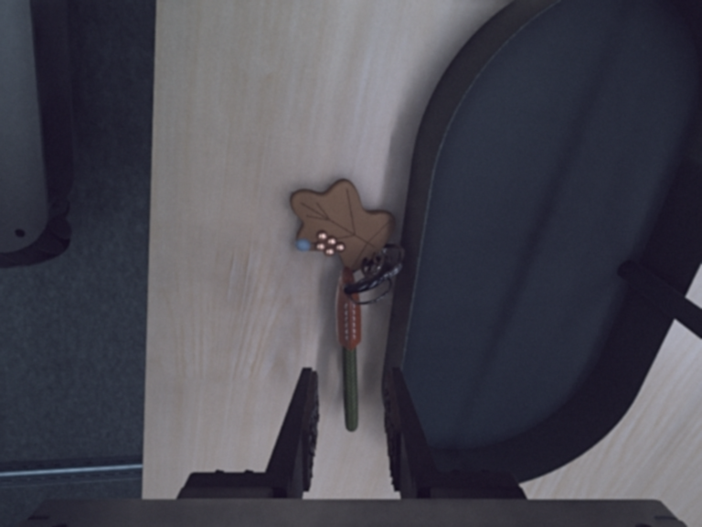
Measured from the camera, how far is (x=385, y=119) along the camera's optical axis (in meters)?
0.221

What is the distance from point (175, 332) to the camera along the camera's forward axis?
256 millimetres

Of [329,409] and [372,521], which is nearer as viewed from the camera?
[372,521]

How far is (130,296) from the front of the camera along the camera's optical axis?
108.8 cm

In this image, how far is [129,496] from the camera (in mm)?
1420

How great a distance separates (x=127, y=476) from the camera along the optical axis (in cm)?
131.8

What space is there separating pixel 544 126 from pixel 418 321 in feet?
0.399

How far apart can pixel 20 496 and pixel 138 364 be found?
56.0 centimetres

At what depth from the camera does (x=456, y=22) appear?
206 millimetres

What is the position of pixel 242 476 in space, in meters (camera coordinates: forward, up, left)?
(0.131, -0.056, 0.028)

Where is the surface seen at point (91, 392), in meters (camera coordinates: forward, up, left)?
(1.202, -0.310, 0.626)

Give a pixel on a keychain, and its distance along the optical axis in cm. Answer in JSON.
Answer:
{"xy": [342, 216], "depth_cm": 23.4}

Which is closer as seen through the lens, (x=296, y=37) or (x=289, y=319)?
(x=296, y=37)

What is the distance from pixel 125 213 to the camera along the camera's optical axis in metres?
0.990

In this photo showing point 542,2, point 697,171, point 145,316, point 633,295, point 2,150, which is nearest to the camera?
point 542,2

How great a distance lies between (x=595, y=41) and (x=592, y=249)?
0.113 meters

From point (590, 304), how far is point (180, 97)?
25.6 centimetres

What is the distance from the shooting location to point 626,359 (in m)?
0.310
